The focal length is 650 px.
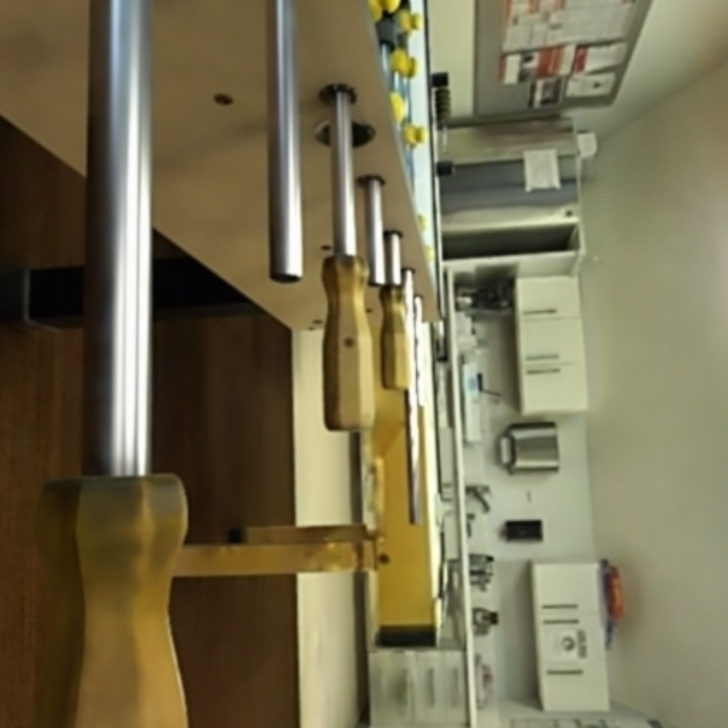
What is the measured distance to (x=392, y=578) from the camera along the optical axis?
5.370ft

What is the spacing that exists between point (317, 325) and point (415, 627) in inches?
33.30

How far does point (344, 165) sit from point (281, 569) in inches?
54.47

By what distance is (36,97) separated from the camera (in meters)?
0.496

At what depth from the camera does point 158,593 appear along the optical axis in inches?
6.01

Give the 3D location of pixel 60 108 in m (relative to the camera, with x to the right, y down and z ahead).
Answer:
(-0.227, -0.190, 0.511)

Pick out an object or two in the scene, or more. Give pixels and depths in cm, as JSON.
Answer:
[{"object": "rod", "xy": [396, 318], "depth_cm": 75.6}]

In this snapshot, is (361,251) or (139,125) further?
(361,251)

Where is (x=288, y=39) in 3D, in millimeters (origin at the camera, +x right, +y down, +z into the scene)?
(-37, -161, 335)

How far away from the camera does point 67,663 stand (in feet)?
0.469

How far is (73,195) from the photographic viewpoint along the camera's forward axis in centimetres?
157.4

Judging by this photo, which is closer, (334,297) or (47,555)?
(47,555)

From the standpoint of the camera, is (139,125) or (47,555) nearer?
(47,555)

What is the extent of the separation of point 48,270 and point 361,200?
848 mm

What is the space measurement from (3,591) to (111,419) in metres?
1.317

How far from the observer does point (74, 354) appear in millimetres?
1526

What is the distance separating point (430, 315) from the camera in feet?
3.959

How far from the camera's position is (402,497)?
1.661 meters
